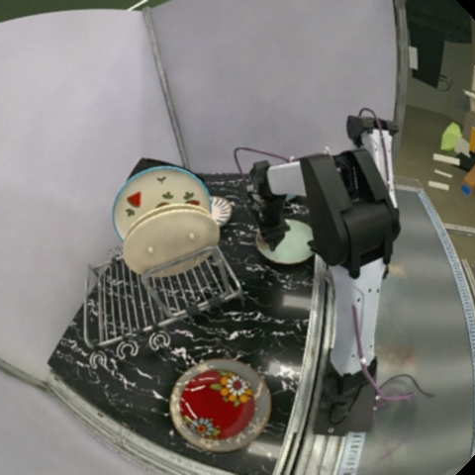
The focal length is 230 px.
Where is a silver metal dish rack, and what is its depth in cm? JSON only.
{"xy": [189, 313], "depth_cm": 50.5}
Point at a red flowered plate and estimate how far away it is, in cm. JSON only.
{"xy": [223, 418], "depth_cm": 36.7}
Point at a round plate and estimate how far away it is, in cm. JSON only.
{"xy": [143, 244], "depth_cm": 35.0}
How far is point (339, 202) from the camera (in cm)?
21.1
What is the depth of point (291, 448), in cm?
31.8
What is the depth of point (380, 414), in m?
0.305
